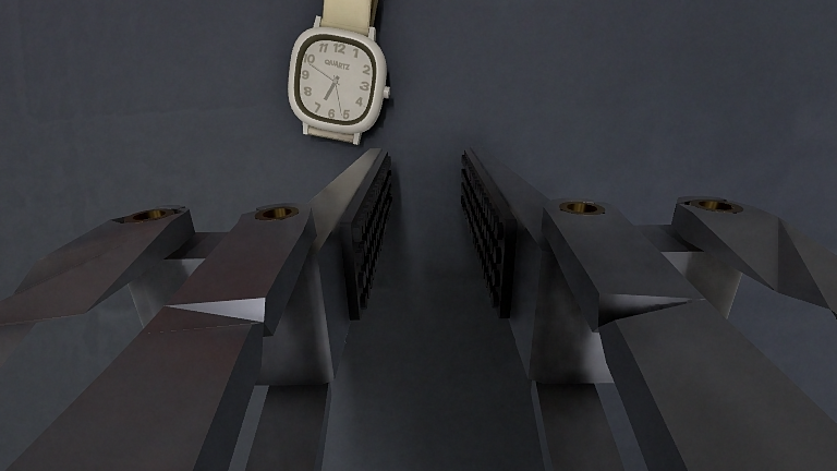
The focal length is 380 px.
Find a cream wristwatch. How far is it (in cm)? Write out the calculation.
Position in the image: (338, 61)
Opposite edges: (289, 72), (386, 72)
Size in the image = 386 - 289 = 97 px
True size ≈ 3.5 cm
Depth = focal length * true size / size in the image = 380 * 3.5 / 97 = 13.7 cm
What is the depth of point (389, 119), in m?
0.151
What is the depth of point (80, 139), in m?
0.154
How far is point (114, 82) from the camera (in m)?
0.153
